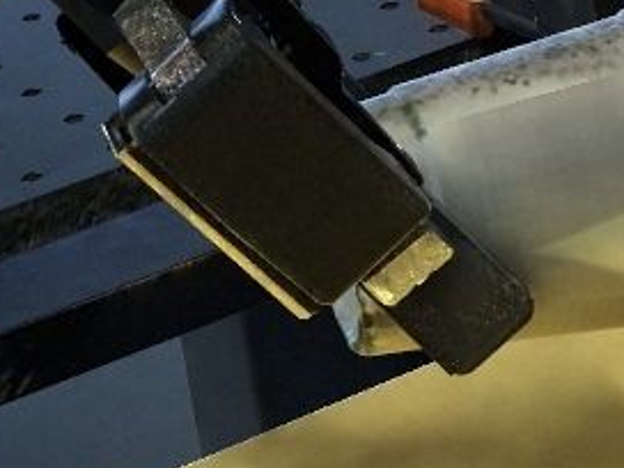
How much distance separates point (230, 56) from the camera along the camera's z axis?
496 mm

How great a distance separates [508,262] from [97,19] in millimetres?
102

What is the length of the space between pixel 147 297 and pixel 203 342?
0.199 meters

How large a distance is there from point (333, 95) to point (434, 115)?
1.50 inches

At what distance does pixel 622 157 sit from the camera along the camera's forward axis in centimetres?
57.3

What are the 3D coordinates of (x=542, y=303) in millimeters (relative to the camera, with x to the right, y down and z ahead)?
(45, 14, 581)

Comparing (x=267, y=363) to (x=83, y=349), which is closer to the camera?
(x=83, y=349)

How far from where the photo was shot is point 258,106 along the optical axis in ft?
1.647

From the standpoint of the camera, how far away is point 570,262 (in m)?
0.576

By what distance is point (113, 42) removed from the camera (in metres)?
0.520

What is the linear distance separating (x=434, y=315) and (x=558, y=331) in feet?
0.117

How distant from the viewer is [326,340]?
0.924m

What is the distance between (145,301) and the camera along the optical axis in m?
0.742

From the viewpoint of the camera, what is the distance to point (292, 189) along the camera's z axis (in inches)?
20.24

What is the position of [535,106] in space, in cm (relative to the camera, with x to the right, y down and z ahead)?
(4.3, -2.5, 57.6)

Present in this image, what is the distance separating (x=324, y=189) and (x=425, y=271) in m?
0.042

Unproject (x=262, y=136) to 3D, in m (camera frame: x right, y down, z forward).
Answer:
(-0.008, -0.017, 0.506)

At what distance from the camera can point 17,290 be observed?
743 mm
